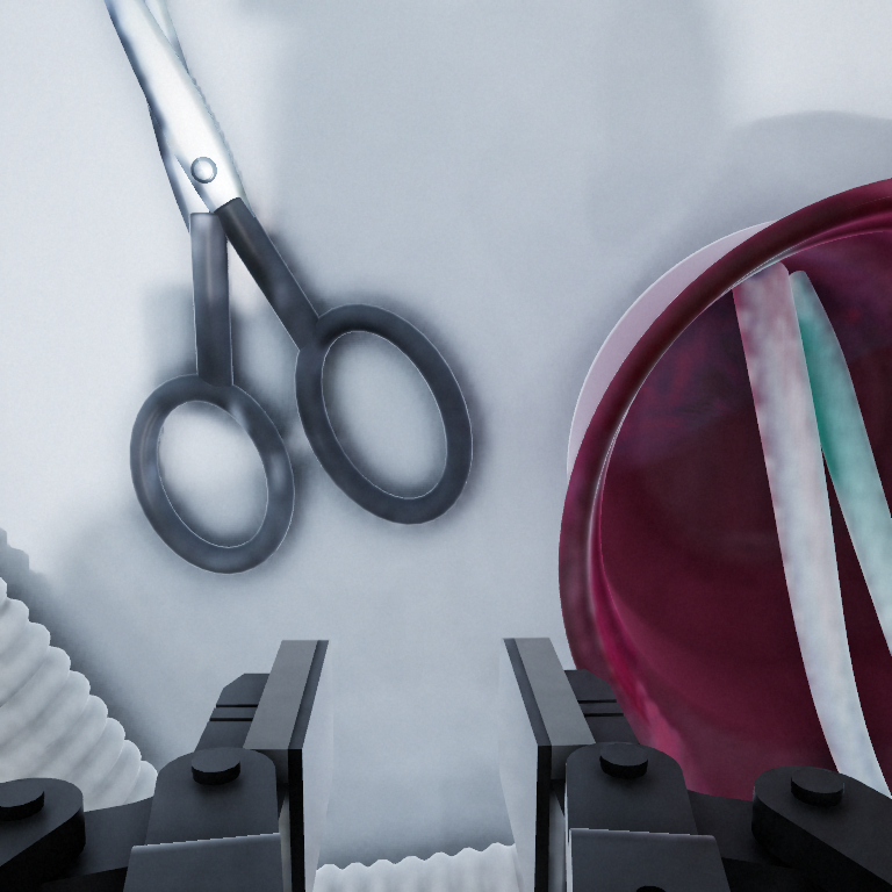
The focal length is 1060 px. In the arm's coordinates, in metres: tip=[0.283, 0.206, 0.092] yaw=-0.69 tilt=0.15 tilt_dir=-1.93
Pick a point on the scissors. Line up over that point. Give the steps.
Scissors: pixel (207, 214)
Spot straight below the gripper: (385, 443)
Offset right in the image ≈ -0.040 m
Offset up in the image ≈ 0.056 m
Image right, in the arm's axes = (cos(yaw), sin(yaw)) = (cos(-0.69), sin(-0.69)) = (0.771, -0.637)
Image up, in the arm's axes = (-sin(yaw), cos(yaw)) = (0.637, 0.771)
Move = offset right * image right + offset up * image up = -0.040 * (0.771, -0.637) + 0.056 * (0.637, 0.771) = (0.005, 0.069) m
New position = tip + move = (0.283, 0.206) + (0.005, 0.069) = (0.288, 0.275) m
Length of the move = sqrt(0.005^2 + 0.069^2) = 0.069 m
Lined up already (within 0.02 m)? 0.069 >= 0.02, so no
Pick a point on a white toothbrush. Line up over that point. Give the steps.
White toothbrush: pixel (792, 503)
Spot straight below the gripper: (385, 443)
Offset right in the image ≈ 0.083 m
Offset up in the image ≈ 0.003 m
Image right, in the arm's axes = (cos(yaw), sin(yaw)) = (cos(-0.69), sin(-0.69)) = (0.771, -0.637)
Image up, in the arm's axes = (-sin(yaw), cos(yaw)) = (0.637, 0.771)
Move = offset right * image right + offset up * image up = 0.083 * (0.771, -0.637) + 0.003 * (0.637, 0.771) = (0.066, -0.051) m
New position = tip + move = (0.283, 0.206) + (0.066, -0.051) = (0.349, 0.155) m
Length of the move = sqrt(0.066^2 + (-0.051)^2) = 0.083 m
Lined up already (within 0.02 m)? 0.083 >= 0.02, so no
